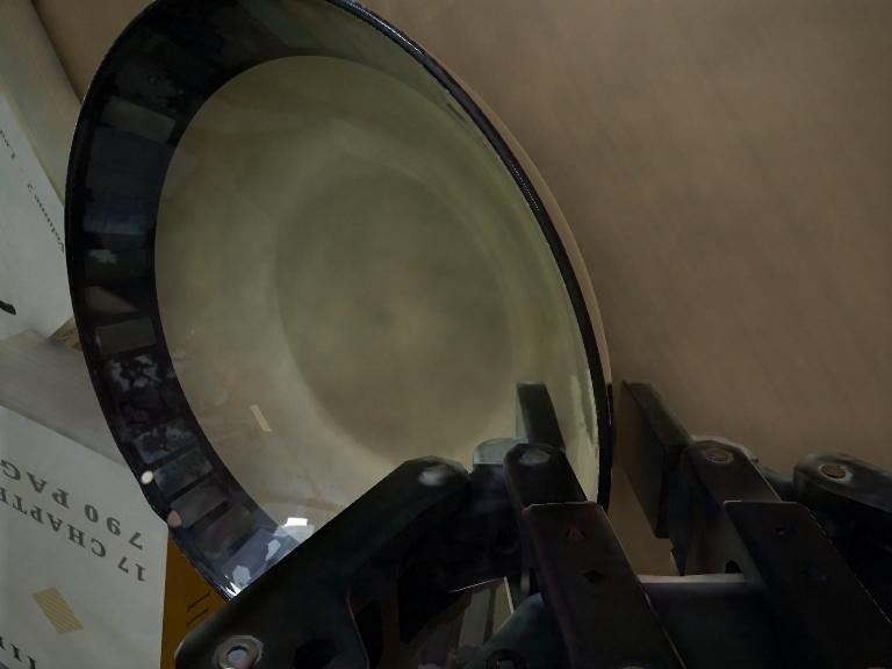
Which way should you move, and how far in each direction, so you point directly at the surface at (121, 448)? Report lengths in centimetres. left 15.6 cm / down 4.4 cm
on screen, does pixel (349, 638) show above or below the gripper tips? below
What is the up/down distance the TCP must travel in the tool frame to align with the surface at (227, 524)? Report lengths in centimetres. down 7.1 cm
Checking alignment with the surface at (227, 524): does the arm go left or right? left
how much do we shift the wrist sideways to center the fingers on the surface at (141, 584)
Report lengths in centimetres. left 17.8 cm
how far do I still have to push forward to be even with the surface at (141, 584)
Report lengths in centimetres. 9.9 cm
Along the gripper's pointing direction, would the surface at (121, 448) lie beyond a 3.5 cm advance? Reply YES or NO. YES
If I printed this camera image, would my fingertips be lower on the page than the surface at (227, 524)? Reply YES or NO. NO
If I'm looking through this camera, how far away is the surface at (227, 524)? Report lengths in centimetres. 24.6 cm
